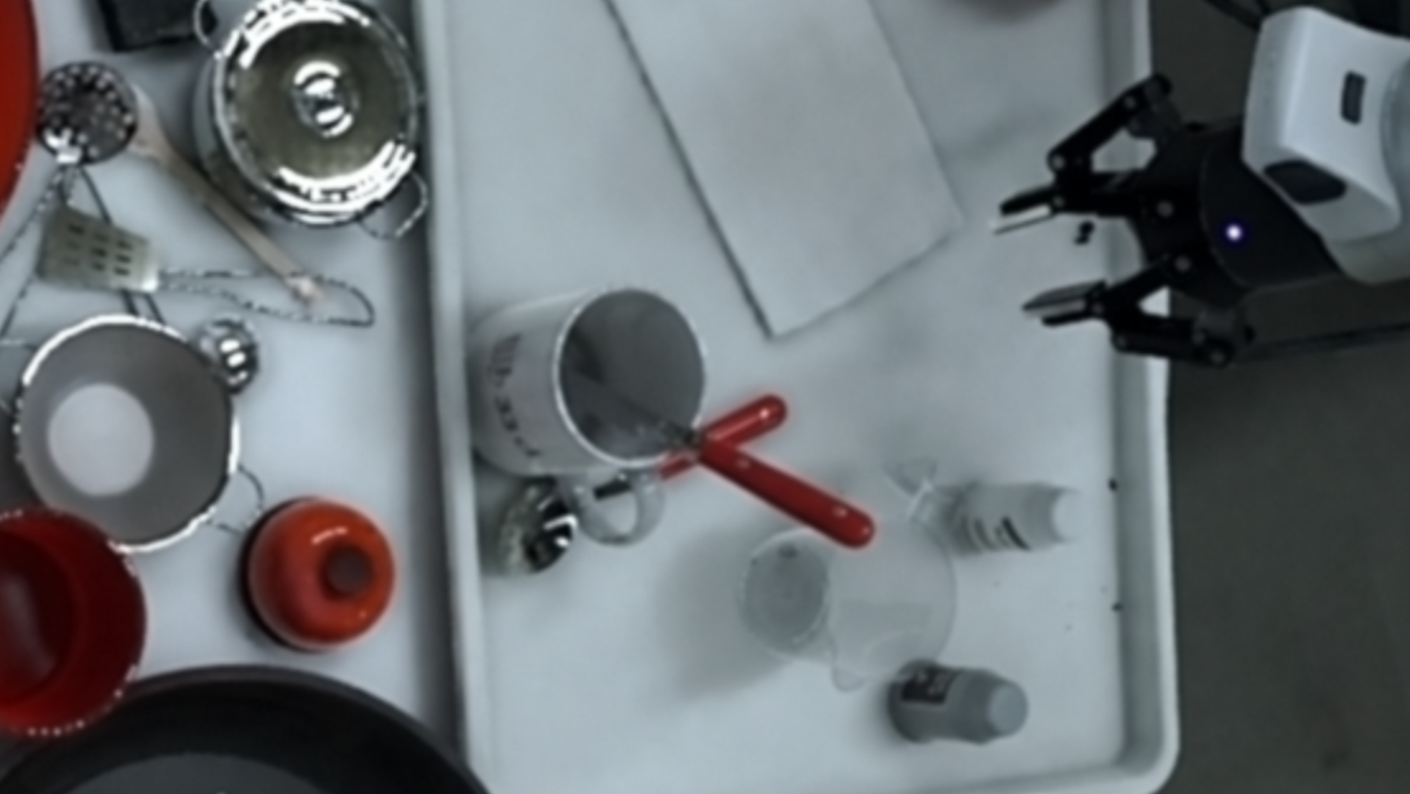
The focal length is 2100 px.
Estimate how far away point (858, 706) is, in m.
1.102
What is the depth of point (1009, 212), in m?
0.995
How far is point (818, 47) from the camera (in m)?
1.070
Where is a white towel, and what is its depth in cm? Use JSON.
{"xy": [833, 156], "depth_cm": 107.7}
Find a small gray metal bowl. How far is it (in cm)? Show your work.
Location: (136, 441)
Opposite edges: (82, 321), (159, 546)
Size in pixels = √((159 - 82)² + (546 - 321)²) = 238 px
Real size ≈ 9.9 cm
Distance = focal length · real size / size in pixels = 2100 · 9.9 / 238 = 87.4 cm
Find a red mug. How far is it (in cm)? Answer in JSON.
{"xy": [44, 660], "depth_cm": 90.7}
